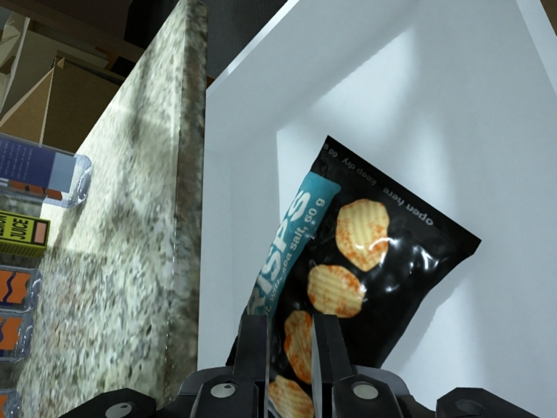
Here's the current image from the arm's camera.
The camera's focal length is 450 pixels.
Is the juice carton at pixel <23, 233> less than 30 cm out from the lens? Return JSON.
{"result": false}

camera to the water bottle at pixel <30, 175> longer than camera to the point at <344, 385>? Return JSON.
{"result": true}

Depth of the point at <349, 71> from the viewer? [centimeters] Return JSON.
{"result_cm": 41.3}

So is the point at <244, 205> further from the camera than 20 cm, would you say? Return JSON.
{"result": true}

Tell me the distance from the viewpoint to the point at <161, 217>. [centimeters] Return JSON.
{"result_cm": 34.5}

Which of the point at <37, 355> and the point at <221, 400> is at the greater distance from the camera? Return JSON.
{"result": "point at <37, 355>"}

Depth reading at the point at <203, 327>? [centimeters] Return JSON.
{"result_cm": 44.4}

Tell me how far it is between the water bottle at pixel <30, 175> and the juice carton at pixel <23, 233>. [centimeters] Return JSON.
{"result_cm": 18.9}

